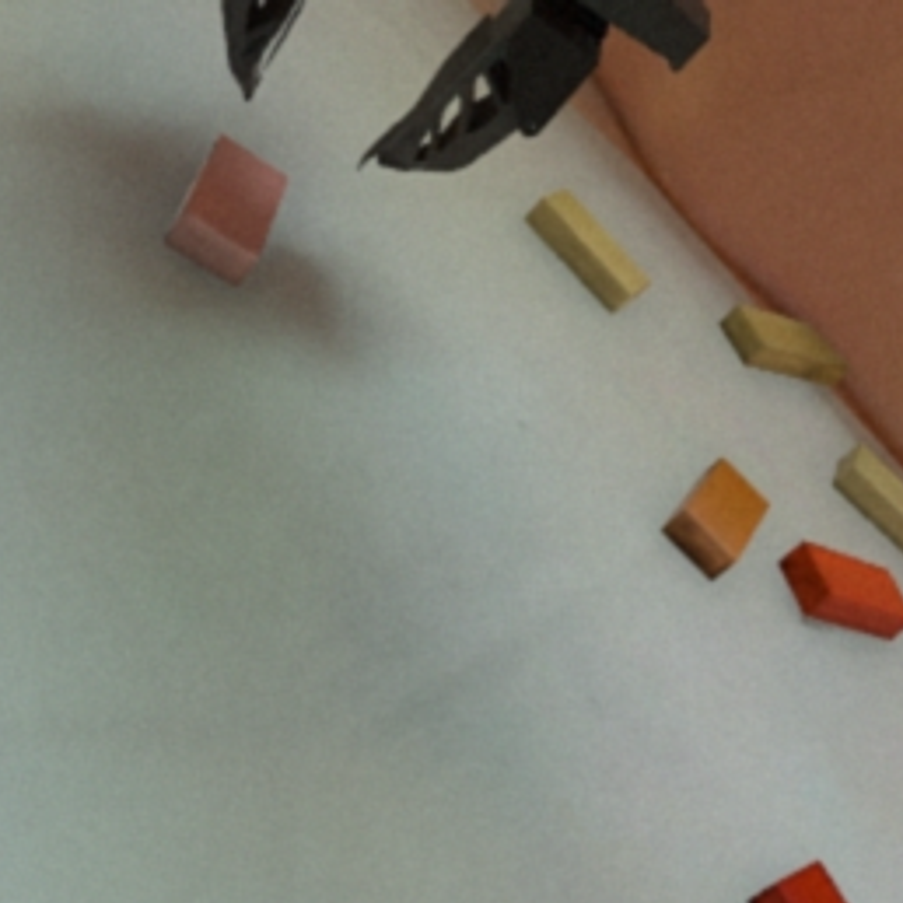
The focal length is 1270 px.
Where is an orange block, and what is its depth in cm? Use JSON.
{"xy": [712, 516], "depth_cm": 47.5}
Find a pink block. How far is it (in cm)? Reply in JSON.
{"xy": [236, 190], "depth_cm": 41.4}
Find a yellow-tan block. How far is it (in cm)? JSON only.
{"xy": [747, 330], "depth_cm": 61.5}
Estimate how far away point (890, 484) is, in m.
0.596
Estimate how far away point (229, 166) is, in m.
0.421
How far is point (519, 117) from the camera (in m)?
0.375
